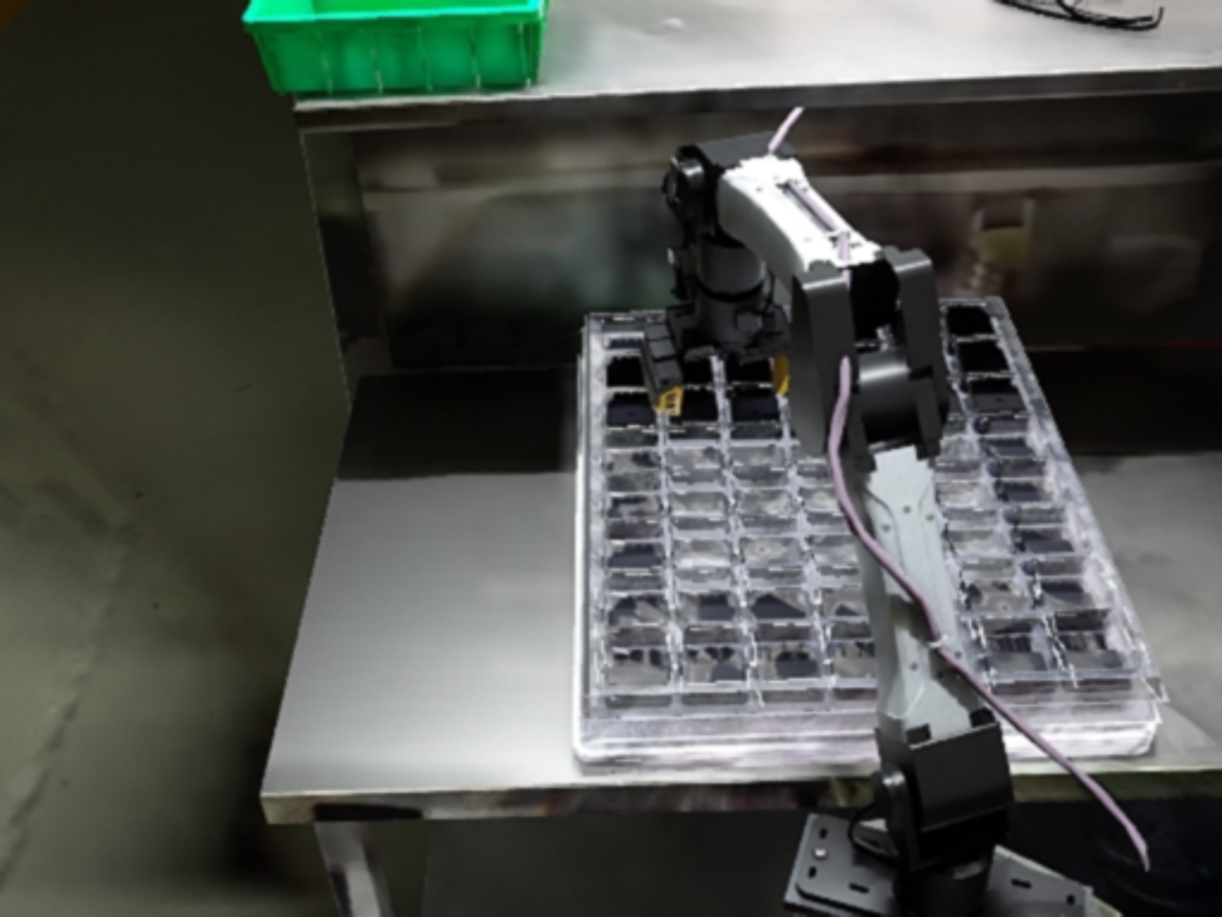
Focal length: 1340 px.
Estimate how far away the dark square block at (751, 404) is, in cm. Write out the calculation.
Real span ≈ 4.7 cm
Endpoints: (728, 404), (777, 404)
Span in pixels = 777 - 728 = 49 px
Distance = focal length * real span / span in pixels = 1340 * 4.7 / 49 = 128.5 cm
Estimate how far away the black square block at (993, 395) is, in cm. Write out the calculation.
Real span ≈ 4.9 cm
Endpoints: (969, 395), (1020, 395)
Span in pixels = 1020 - 969 = 51 px
Distance = focal length * real span / span in pixels = 1340 * 4.9 / 51 = 128.7 cm
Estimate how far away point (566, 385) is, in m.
1.487
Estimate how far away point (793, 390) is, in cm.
91.6
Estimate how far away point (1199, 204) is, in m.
1.394
